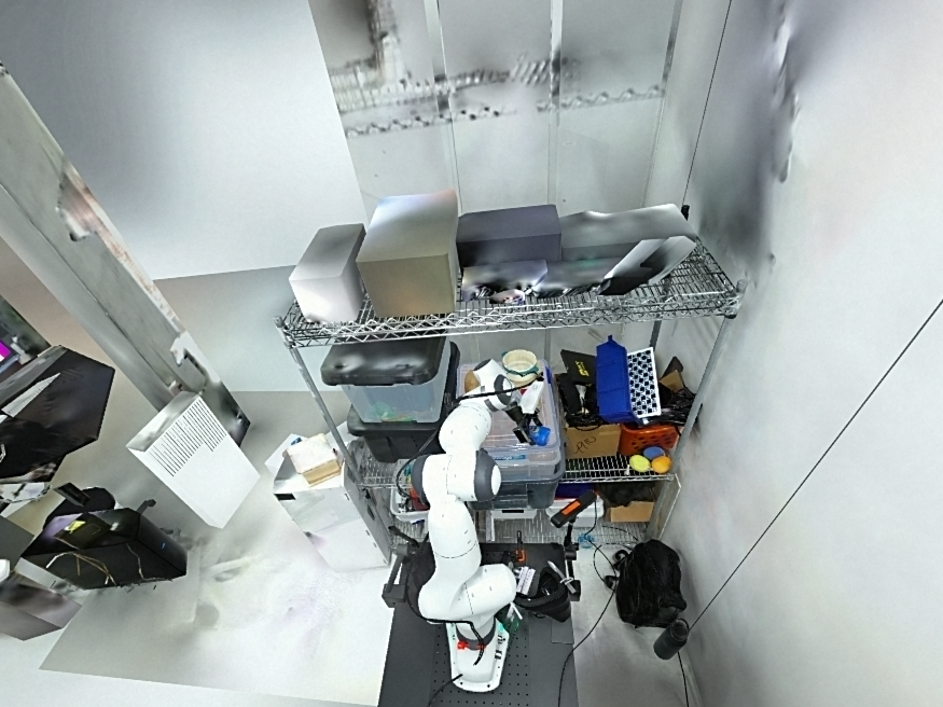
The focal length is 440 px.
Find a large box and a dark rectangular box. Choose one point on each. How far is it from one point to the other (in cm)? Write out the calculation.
Large box: at (415, 238), depth ≈ 125.2 cm
Dark rectangular box: at (513, 227), depth ≈ 138.5 cm
Offset across the image ≈ 30.6 cm
Depth offset = 138.5 − 125.2 = 13.3 cm
Distance = √(offset across the image² + depth offset²) = √(30.6² + 13.3²) = 33.4 cm
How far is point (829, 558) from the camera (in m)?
1.032
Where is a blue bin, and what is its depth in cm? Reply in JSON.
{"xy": [613, 399], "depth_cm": 169.7}
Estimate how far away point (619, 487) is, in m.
2.137
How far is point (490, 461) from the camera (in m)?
1.017
